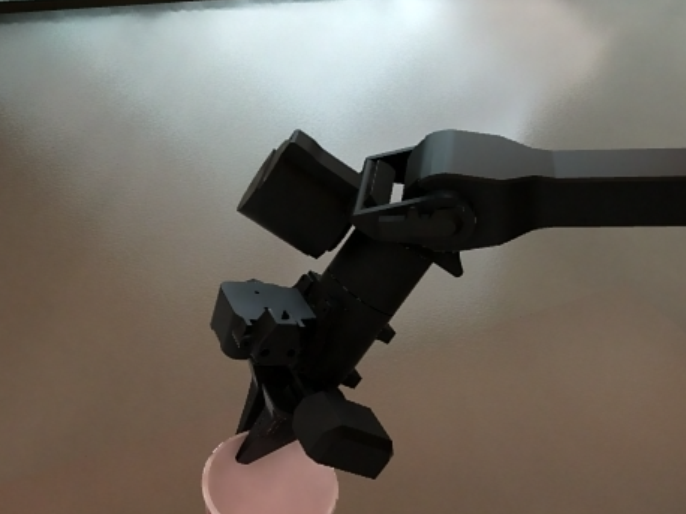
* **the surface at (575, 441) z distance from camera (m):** 1.83
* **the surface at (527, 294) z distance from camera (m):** 2.27
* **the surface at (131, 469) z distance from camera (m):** 1.64
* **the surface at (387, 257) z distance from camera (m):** 0.50
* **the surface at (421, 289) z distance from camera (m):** 2.23
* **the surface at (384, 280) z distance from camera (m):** 0.51
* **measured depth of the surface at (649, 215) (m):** 0.46
